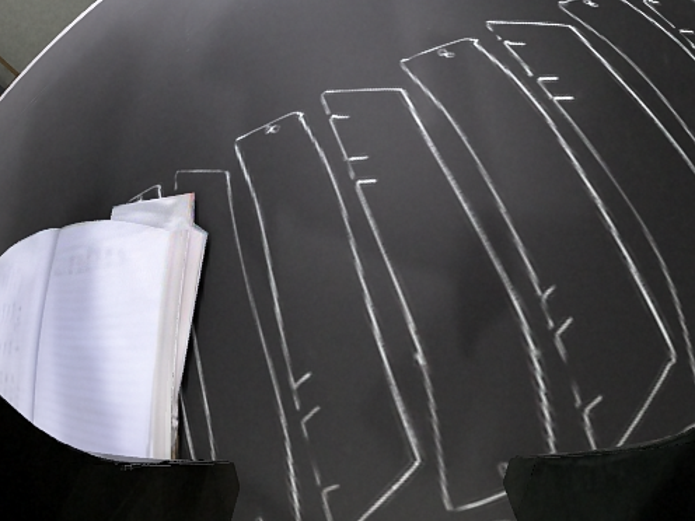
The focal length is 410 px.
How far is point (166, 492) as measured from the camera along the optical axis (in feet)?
0.213

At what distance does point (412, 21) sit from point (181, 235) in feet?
0.663

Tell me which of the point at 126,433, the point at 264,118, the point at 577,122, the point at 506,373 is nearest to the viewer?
the point at 506,373

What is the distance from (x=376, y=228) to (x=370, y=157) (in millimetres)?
42

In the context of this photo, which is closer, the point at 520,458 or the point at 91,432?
the point at 520,458

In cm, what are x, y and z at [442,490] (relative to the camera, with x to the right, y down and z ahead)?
(3.7, 9.4, 14.3)

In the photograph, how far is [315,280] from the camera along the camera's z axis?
7.68 inches

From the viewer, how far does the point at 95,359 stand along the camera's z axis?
0.220m

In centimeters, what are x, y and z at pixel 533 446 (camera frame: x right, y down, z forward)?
(7.2, 7.4, 13.6)

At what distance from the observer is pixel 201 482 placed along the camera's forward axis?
0.081 meters

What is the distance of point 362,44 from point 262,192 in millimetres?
120

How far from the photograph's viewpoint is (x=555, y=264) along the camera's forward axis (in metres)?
0.156

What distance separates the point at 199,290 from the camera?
0.220 meters

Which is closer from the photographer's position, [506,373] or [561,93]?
[506,373]

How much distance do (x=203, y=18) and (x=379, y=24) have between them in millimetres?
211

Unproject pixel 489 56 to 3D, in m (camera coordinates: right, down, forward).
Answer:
(0.082, -0.117, 0.203)

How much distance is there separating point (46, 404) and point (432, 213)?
293 mm

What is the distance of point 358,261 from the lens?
0.190 metres

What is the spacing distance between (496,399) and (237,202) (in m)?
0.174

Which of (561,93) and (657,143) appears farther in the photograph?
(561,93)

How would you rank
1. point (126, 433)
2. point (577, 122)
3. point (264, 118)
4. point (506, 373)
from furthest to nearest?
point (264, 118) → point (126, 433) → point (577, 122) → point (506, 373)

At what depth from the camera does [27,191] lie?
377 mm

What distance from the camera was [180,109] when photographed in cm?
29.1
